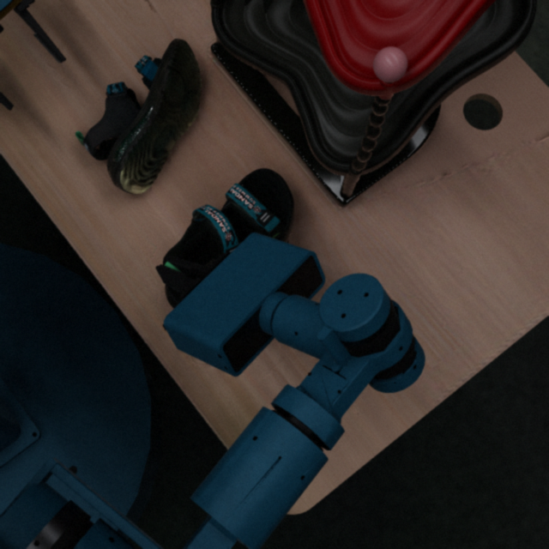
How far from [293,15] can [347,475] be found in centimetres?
52.6

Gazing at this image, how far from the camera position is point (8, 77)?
1199 millimetres

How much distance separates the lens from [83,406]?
142.0 cm

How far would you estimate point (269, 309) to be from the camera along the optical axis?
2.973 feet

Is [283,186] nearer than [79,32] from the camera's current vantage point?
Yes

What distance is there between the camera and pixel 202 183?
46.23 inches

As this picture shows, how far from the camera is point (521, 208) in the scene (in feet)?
3.88

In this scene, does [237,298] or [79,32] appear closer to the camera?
[237,298]

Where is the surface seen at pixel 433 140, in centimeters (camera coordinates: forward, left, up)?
(120.1, -19.7, 16.6)

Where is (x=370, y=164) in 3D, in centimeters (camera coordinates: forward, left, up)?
(107.0, -10.6, 12.2)

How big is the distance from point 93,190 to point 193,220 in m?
0.18

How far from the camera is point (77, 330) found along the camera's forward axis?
4.752ft

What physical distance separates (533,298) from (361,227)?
0.22 metres

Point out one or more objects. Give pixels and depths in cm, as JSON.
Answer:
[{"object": "black sandal", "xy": [180, 71], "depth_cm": 113.8}]

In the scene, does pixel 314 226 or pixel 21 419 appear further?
pixel 21 419

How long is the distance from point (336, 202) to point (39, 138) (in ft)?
1.22

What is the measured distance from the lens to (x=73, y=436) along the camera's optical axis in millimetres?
1408

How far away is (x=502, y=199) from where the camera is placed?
118.5 centimetres
